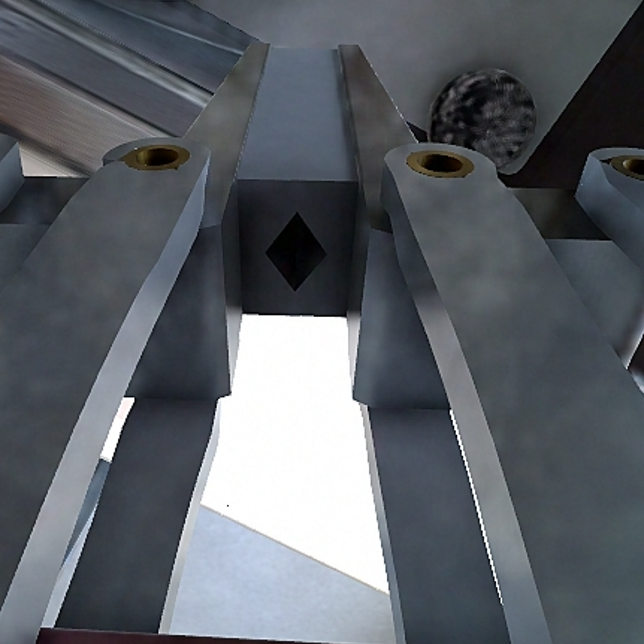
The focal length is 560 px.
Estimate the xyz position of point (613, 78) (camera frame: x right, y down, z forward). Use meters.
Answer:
(0.166, -0.142, 0.317)

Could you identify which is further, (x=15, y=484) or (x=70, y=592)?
(x=70, y=592)

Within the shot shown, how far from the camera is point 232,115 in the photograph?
72 mm

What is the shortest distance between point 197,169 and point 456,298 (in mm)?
26

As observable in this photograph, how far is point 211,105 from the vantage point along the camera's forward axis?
75 millimetres

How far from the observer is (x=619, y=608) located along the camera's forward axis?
0.02 meters

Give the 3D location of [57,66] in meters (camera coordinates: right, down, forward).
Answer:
(-0.087, -0.084, 0.167)

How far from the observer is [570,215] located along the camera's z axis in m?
0.05

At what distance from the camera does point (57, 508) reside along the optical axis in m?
0.02

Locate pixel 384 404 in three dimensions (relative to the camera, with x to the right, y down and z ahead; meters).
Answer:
(0.006, 0.008, 0.063)

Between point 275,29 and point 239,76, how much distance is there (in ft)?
0.93

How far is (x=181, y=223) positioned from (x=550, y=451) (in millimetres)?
29

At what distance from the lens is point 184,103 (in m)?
0.20

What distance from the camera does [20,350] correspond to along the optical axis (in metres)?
0.03

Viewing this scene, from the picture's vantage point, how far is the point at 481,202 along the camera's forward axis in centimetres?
4.4

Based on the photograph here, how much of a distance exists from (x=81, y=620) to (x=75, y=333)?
0.03 metres

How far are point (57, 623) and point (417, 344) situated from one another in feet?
0.13

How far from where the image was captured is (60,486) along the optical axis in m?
0.02

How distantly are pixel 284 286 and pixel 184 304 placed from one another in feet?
0.06
